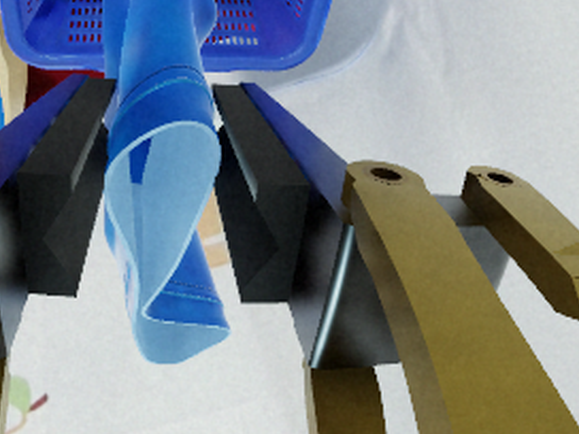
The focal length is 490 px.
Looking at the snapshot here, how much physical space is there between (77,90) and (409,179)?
0.257ft

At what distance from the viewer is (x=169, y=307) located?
0.183m

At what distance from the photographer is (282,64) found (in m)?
0.419

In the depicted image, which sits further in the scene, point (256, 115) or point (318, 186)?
point (256, 115)

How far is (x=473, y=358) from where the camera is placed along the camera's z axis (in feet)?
0.099

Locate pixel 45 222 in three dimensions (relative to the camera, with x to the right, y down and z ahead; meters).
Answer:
(-0.033, 0.001, 0.061)

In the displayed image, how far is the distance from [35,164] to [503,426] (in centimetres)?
6.2

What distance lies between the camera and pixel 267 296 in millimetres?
75

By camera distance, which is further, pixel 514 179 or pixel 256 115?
pixel 256 115

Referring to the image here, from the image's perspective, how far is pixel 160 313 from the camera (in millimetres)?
177

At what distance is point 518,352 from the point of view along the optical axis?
0.102 ft

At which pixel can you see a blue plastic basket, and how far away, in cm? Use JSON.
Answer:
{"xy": [275, 45], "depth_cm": 41.8}

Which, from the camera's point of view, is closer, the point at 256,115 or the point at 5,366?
the point at 5,366

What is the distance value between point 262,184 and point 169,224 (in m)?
0.079

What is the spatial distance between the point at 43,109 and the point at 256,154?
4.2cm

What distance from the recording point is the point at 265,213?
0.225 ft

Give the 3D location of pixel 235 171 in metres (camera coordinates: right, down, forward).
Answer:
(-0.011, -0.010, 0.103)

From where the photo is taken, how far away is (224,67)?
40.7cm
